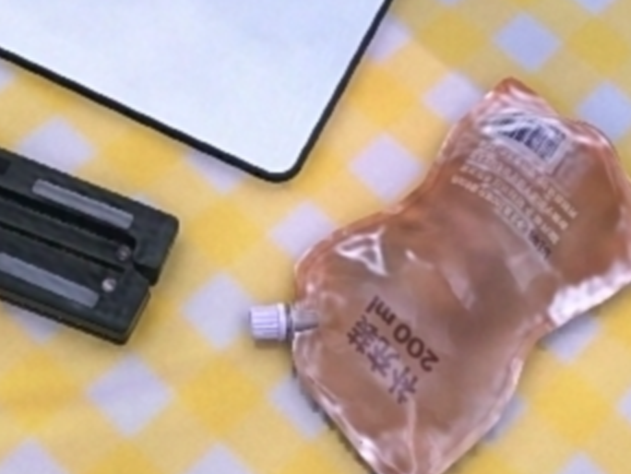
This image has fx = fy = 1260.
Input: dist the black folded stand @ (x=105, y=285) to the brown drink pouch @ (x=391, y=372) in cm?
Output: Approx. 12.8 cm
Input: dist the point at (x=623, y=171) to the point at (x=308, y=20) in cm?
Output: Approx. 17.1 cm
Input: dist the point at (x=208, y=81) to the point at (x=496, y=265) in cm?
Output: Approx. 16.4 cm
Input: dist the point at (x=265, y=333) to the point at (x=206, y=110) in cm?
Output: Approx. 11.9 cm
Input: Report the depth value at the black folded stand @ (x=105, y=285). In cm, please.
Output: Approx. 54.1 cm
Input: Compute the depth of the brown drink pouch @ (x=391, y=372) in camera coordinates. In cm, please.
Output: Approx. 53.8 cm
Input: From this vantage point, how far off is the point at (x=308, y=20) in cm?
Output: Approx. 62.7 cm
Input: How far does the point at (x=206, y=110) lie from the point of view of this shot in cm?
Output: Approx. 59.7 cm
